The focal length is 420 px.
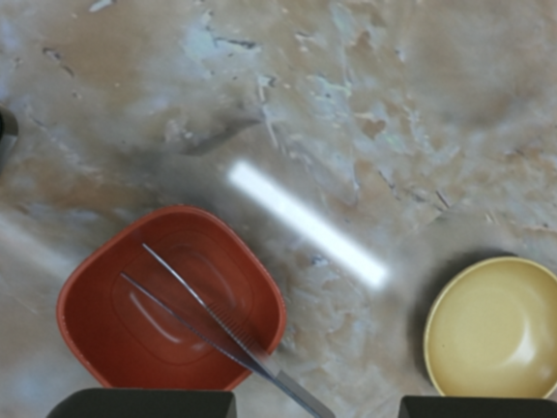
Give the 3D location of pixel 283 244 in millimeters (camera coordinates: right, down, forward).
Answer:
(3, 20, 239)

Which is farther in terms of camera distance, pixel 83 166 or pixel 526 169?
pixel 526 169

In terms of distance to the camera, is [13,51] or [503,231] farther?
[503,231]

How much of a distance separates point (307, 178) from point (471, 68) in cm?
11.9

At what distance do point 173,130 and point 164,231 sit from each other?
0.180 ft

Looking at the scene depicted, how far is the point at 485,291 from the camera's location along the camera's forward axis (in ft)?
0.816

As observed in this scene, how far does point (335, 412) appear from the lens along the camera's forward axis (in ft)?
0.822

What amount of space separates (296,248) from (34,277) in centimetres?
13.9

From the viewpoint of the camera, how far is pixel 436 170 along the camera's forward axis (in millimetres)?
243

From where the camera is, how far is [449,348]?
24.9 cm

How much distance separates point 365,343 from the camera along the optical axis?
249 mm

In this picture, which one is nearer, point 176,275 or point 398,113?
point 176,275

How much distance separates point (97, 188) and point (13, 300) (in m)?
0.073

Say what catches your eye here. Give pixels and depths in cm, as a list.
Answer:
- yellow round dish (514,330): 25.3 cm
- metal tweezers (257,361): 19.5 cm

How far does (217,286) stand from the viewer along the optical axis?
23.4cm

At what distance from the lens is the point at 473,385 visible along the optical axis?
250 mm

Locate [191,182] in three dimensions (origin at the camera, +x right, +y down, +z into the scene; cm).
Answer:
(-4.7, -1.5, 23.2)

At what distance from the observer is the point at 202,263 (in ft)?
0.763
